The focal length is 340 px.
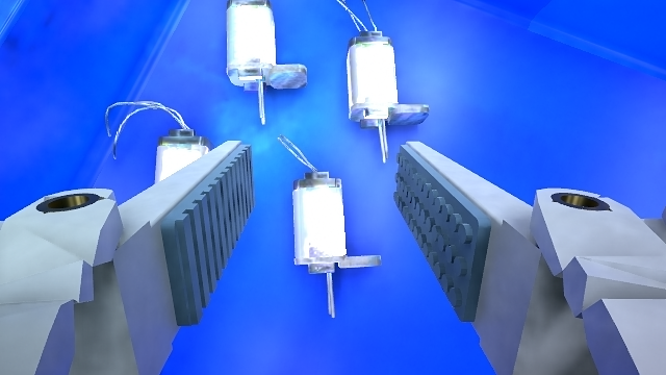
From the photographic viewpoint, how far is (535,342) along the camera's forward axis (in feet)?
0.142

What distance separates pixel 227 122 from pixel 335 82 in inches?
2.59

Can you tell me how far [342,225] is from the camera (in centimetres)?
16.7

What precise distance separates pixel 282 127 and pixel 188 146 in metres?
0.051

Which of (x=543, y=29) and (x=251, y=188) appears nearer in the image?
(x=251, y=188)

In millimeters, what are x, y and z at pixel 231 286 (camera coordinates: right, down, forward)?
(-52, 51, 176)

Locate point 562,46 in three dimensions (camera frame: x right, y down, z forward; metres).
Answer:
(0.143, -0.088, 0.214)

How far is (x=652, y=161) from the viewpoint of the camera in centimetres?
20.3

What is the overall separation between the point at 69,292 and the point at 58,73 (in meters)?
0.163

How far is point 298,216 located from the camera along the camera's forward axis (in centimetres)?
16.5

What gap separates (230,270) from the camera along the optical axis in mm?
177

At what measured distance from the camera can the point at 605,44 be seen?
21.1cm

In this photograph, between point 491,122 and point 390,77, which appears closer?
point 390,77

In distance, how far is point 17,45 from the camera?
0.411ft

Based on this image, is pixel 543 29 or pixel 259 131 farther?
pixel 543 29

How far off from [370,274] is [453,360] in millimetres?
60

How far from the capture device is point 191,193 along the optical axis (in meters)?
0.061

